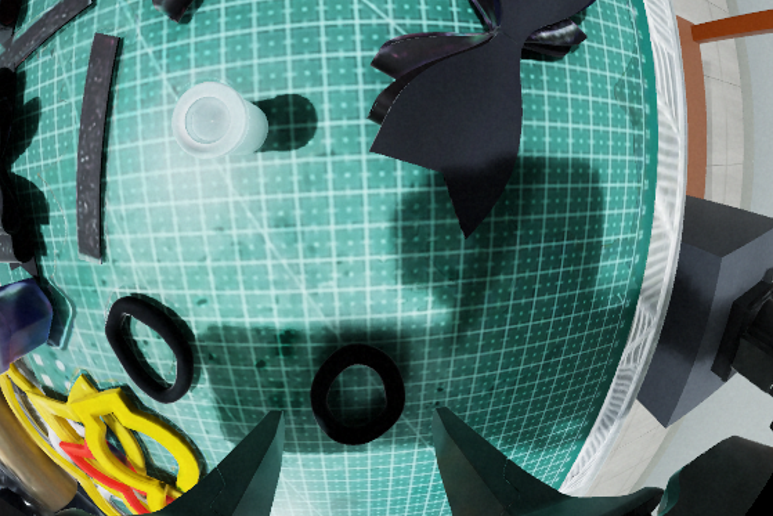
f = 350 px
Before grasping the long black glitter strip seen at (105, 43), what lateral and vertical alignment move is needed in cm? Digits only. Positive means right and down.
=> -8.4, -12.9
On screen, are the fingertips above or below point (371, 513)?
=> above
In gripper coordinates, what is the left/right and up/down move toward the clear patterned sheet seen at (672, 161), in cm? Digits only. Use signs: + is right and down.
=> 13.7, -9.4
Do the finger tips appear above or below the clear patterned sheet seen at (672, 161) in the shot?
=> below
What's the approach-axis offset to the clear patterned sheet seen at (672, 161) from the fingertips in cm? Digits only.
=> 1.3
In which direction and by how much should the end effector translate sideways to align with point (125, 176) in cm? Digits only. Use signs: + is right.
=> -7.7
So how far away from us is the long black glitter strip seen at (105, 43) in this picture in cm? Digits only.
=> 8.6
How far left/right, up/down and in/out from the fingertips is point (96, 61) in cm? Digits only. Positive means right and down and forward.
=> -8.8, -12.3, 0.8
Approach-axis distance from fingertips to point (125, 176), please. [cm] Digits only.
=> 1.1
